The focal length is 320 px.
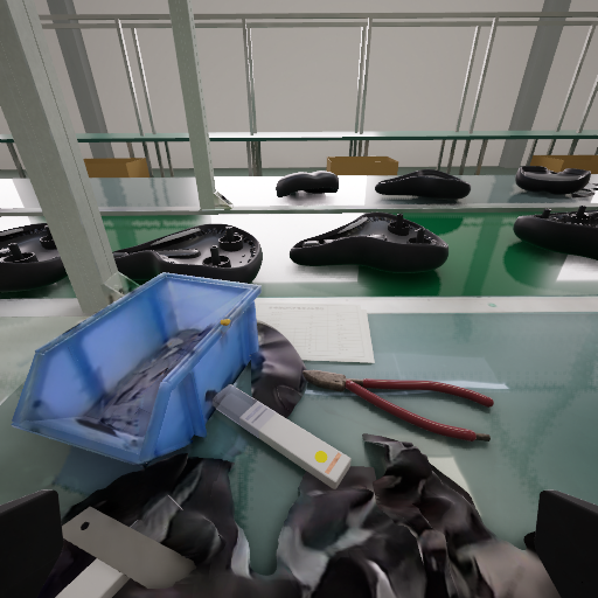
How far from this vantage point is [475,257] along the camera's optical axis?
60.2 cm

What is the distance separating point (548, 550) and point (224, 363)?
24.9 cm

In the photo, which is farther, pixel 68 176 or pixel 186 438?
pixel 68 176

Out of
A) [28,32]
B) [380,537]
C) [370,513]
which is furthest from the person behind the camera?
[28,32]

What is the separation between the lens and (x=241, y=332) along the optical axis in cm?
30.6

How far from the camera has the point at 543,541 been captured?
65mm

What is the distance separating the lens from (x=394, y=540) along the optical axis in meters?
0.174

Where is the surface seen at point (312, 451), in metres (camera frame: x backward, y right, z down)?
(-0.232, 0.010, 0.110)

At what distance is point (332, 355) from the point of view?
0.336 meters

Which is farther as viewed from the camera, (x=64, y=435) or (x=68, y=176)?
(x=68, y=176)

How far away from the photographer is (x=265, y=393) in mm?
287

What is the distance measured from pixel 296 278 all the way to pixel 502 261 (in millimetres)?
382

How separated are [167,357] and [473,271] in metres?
0.496

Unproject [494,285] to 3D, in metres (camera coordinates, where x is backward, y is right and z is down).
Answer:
(-0.503, 0.305, -0.021)

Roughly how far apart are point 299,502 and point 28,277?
0.492m

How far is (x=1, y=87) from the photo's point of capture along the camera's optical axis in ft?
0.971

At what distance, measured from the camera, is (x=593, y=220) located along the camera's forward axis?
2.124 ft
